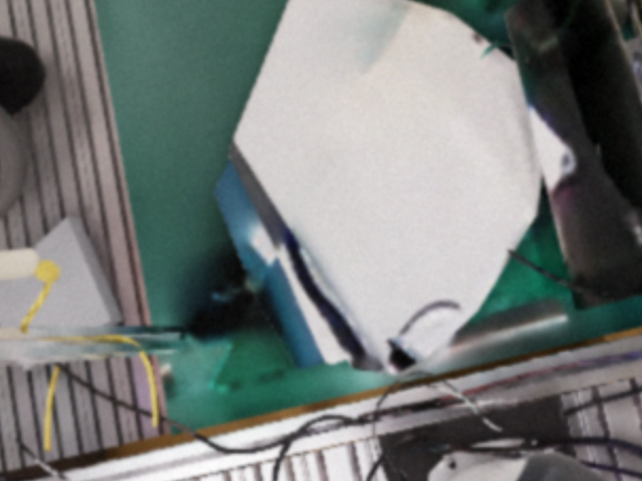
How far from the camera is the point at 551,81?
0.941 m

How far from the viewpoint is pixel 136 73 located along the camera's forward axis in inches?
48.99

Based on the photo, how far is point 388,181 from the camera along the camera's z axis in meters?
1.072

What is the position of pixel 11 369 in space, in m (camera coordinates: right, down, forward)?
(-0.399, 0.167, 1.303)

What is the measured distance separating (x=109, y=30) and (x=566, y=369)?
2.418ft

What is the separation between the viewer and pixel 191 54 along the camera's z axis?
3.977 ft

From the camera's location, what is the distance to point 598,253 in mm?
913

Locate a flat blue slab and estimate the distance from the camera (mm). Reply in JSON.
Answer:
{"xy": [234, 210], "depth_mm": 1170}

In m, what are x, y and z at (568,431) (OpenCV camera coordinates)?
(0.257, 0.198, 0.952)

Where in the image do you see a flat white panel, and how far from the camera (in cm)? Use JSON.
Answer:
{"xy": [390, 107], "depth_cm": 107.5}

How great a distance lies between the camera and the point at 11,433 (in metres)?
1.297

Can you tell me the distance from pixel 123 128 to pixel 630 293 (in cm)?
69.1

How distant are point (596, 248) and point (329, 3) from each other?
44.3cm

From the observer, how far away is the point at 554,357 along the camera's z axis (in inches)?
37.95

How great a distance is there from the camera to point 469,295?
1026 mm
